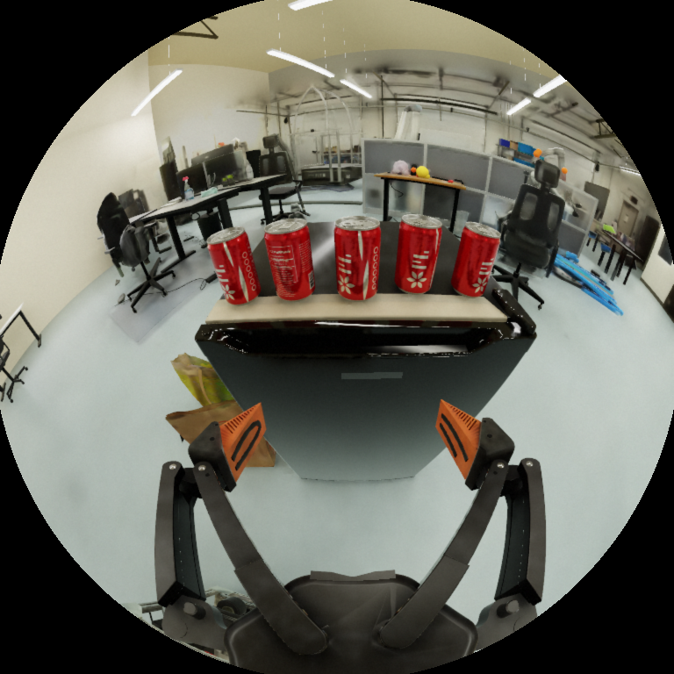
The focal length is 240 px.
Say the depth of the red soda can at 240,273.
0.282 metres.
How far does the surface at 421,320 lie from the point of view of this shot?
0.278 metres.
What's the camera's distance to the surface at 182,346?
1.421 metres.
how far away is the surface at 374,550 from the camera in this shot
0.617 metres.
How far back from the lens is the surface at 437,277?
0.351 metres.
Work out how far the surface at 419,343 is from the camera's viewpoint.
0.288 metres.
How far off is the surface at 382,265 from whoever took this picture?
0.381 metres.
Can you measure the surface at 419,343 to the red soda can at 240,273?
0.245 metres.
